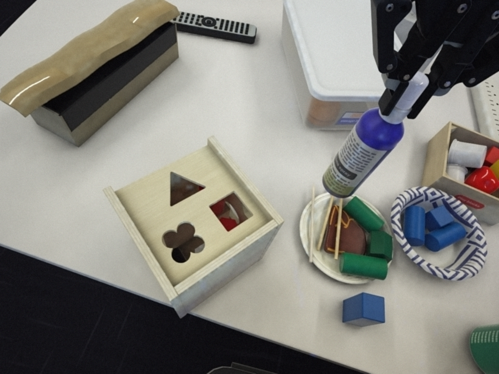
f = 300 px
Input: Can I get the width of the green cylindrical block at (378, 268) (inches)?
Output: 1.1
